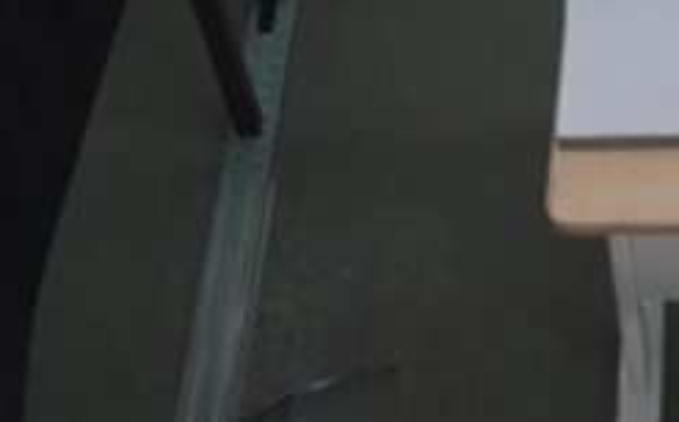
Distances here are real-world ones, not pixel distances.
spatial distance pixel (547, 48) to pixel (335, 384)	73 centimetres
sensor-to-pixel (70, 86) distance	305 centimetres
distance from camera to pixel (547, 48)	303 centimetres
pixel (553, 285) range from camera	270 centimetres
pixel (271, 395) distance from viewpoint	266 centimetres
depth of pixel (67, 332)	282 centimetres
